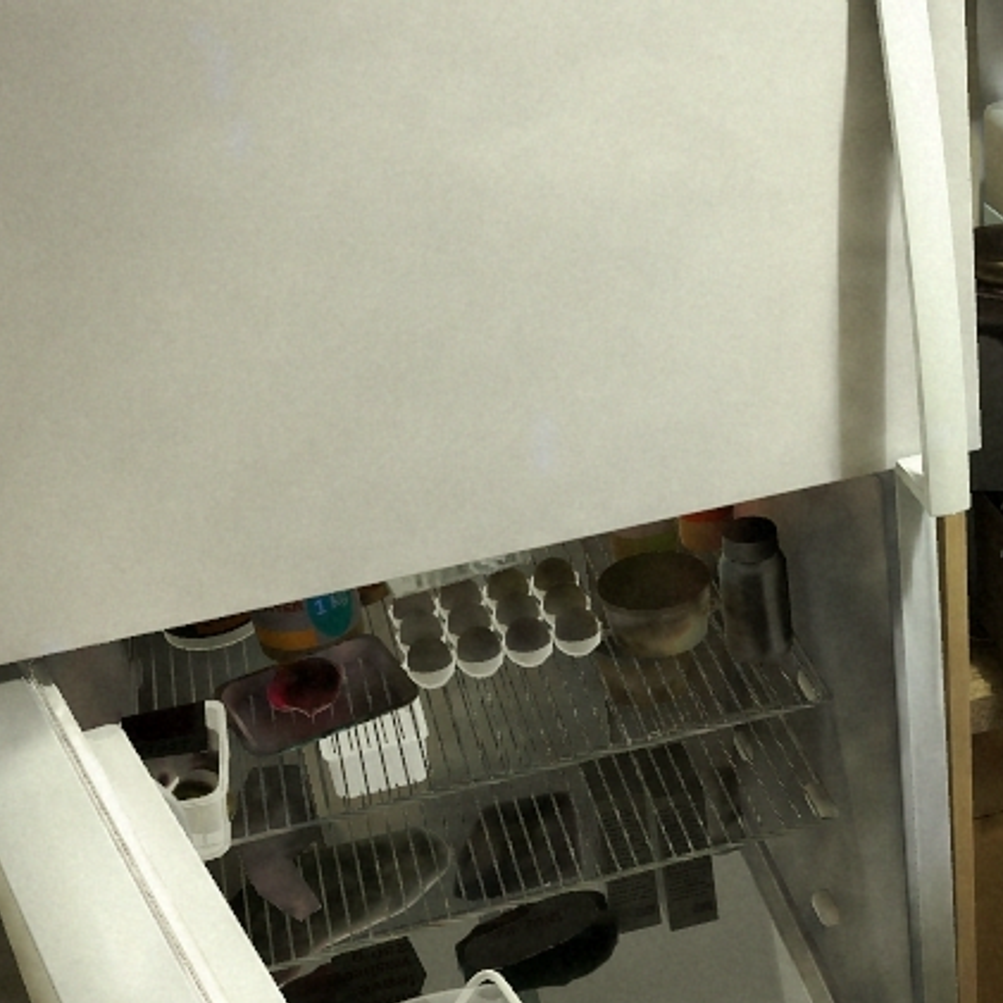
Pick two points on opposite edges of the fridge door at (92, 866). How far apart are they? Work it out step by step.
True size ≈ 15.3 cm
Edges: (2, 920), (185, 812)
Size in pixels = sqrt((185 - 2)^2 + (920 - 812)^2) = 212 px
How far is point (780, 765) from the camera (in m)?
2.187
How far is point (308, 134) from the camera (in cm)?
123.3
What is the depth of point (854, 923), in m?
2.000
